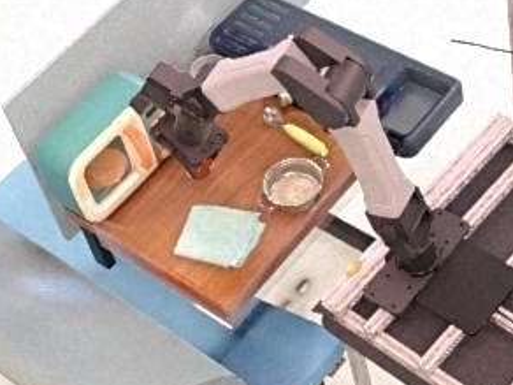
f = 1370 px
- width across the blue cloth: 0.4 ft
